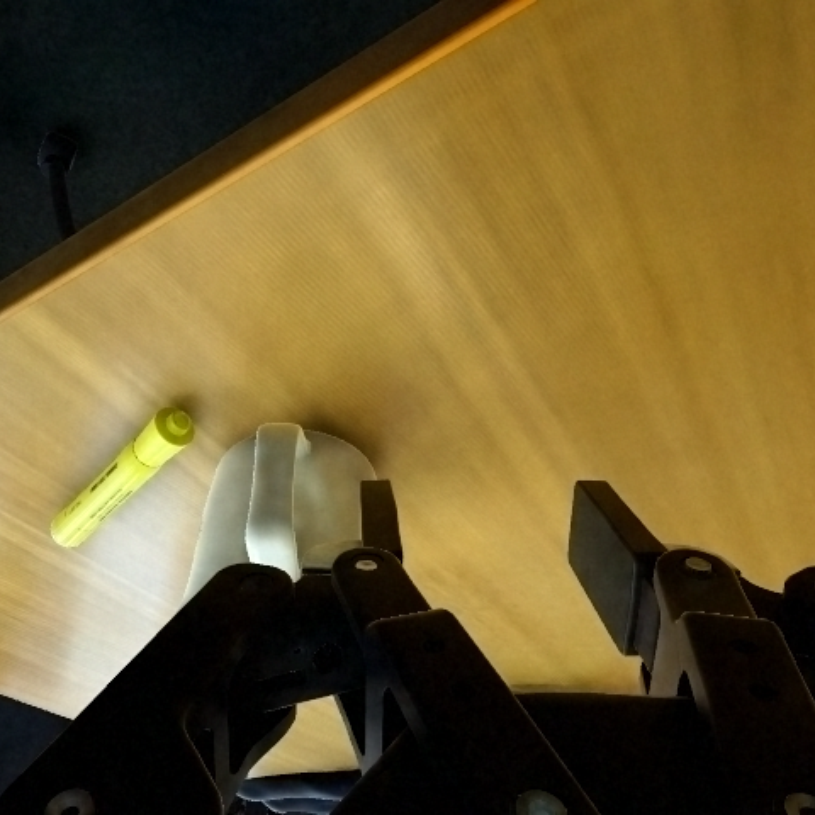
Query: For the fingers to point straight at the yellow marker at column 75, row 527, how much horizontal and vertical travel is needed?
Result: 16.3 centimeters left, 8.5 centimeters down
Query: What advance is still needed to bring the fingertips level with the yellow marker at column 75, row 527?
Result: 16.0 centimeters
Query: Move the end effector until it points at the spot at pixel column 640, row 11 — how far in each direction, sideways and vertical?
Result: 4.3 centimeters right, 11.8 centimeters up
Query: What move in the plane normal to the approach direction makes the tool tip face the spot at pixel column 681, row 29 head-on?
Result: 5.5 centimeters right, 11.4 centimeters up
Query: To center the spot at pixel column 73, row 523 on the gripper's axis, what sideways and vertical motion is required?
Result: 16.3 centimeters left, 8.2 centimeters down
Query: How far ahead of the fingertips, along the gripper's axis, is the spot at pixel column 681, row 29?
Result: 5.1 centimeters
